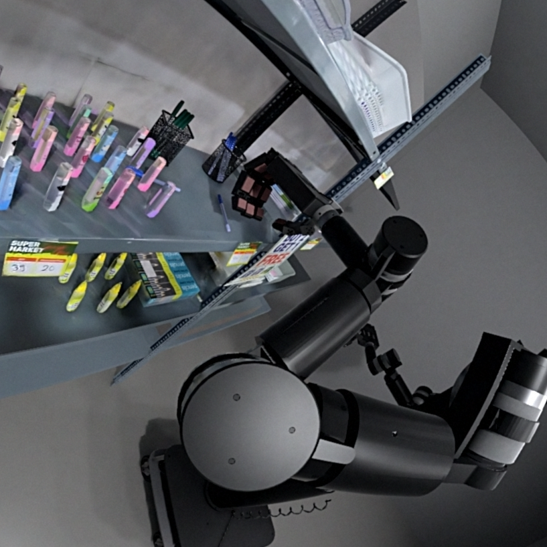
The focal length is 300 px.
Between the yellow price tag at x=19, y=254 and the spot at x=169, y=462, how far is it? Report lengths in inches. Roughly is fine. About 44 inches
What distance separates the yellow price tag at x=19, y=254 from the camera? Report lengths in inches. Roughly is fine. About 11 inches
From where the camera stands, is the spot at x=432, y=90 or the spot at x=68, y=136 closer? The spot at x=68, y=136
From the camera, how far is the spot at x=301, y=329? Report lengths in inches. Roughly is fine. About 13 inches
